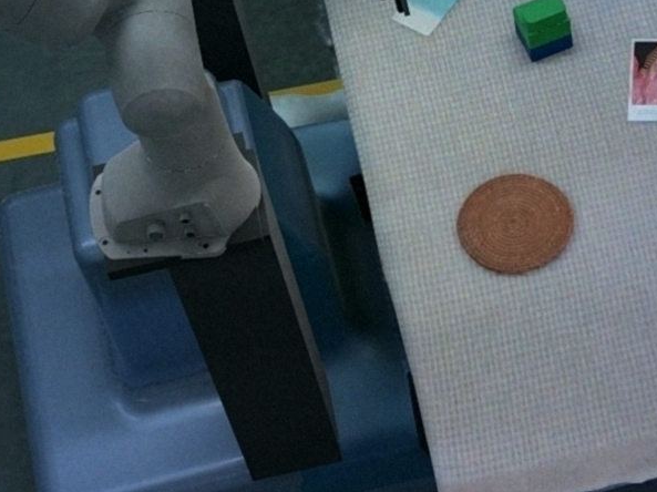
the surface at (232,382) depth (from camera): 11 feet
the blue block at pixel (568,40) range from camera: 11 feet
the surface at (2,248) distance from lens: 13 feet
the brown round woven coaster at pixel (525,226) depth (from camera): 11 feet
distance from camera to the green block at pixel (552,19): 11 feet
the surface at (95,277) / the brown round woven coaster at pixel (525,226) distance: 2 feet
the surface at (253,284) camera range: 10 feet
